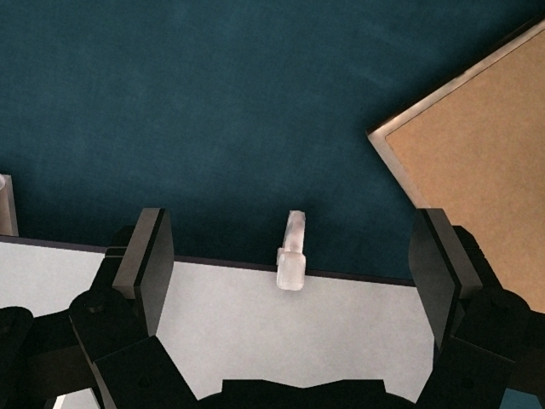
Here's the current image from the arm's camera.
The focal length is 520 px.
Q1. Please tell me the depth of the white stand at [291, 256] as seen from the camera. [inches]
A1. 8.7

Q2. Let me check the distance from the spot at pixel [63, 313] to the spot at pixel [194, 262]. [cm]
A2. 10.8

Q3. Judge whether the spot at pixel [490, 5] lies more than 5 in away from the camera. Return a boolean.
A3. true

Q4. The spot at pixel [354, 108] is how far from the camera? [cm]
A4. 23.4

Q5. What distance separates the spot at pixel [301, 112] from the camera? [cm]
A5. 23.5

